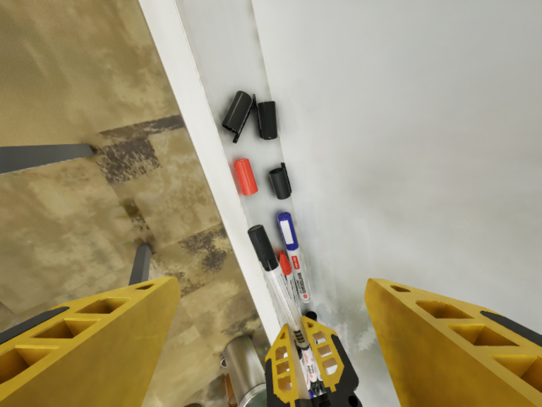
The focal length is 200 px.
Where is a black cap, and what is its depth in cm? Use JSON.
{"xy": [233, 121], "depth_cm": 16.2}
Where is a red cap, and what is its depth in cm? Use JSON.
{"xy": [246, 179], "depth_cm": 18.2}
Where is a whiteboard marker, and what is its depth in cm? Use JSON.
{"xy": [286, 307], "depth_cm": 18.8}
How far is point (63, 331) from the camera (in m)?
0.058
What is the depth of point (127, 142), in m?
0.795
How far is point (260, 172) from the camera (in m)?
0.203
